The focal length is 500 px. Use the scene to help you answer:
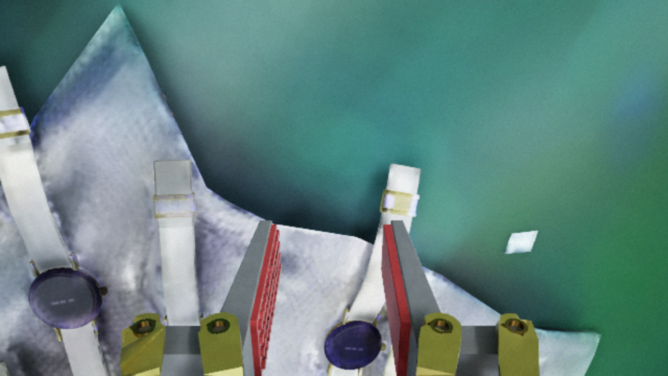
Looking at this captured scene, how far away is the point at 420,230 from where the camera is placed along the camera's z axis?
30.4 cm

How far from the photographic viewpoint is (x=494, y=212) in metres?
0.307

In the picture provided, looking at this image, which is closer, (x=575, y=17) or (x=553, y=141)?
(x=575, y=17)

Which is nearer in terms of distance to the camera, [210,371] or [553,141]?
[210,371]

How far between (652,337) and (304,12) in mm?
342

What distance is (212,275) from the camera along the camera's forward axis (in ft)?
0.910

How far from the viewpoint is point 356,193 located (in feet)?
0.945

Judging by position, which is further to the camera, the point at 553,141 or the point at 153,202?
the point at 553,141

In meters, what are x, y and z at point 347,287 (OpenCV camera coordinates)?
(0.008, 0.058, 0.294)

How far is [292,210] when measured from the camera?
28.6 cm

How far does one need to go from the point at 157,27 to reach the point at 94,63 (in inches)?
1.30

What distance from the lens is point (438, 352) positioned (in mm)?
124

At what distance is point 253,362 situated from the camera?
0.485 ft

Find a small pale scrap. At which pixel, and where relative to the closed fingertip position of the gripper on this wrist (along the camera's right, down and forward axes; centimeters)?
(514, 245), offset (11.4, 1.3, 12.0)

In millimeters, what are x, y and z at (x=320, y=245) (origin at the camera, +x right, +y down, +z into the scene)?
(-7, 32, 280)

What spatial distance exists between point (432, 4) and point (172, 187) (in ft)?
0.519

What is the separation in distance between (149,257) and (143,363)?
0.503 feet

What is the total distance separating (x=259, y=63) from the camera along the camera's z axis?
0.824ft
